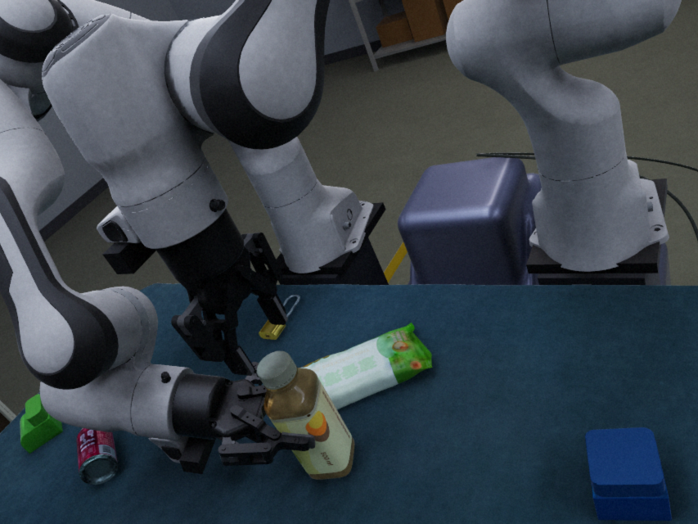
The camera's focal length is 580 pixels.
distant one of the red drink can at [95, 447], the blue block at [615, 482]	The red drink can
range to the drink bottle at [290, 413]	640 mm
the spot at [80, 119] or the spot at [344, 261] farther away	The spot at [344, 261]
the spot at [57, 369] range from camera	596 mm
